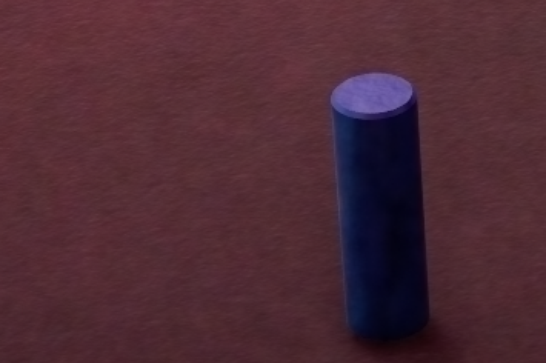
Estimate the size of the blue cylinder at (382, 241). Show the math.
True span ≈ 5.1 cm
Endpoints: (372, 74), (388, 341)
Apparent span = √((388 - 372)² + (341 - 74)²) = 267 px
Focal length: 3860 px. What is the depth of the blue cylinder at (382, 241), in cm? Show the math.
Distance from the camera = focal length · true span / apparent span = 3860 · 5.1 / 267 = 73.7 cm
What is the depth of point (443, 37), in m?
0.798
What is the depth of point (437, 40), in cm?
79.7
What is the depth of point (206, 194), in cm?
75.1
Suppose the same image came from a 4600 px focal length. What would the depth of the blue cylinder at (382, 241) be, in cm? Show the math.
Distance from the camera = focal length · true span / apparent span = 4600 · 5.1 / 267 = 87.9 cm
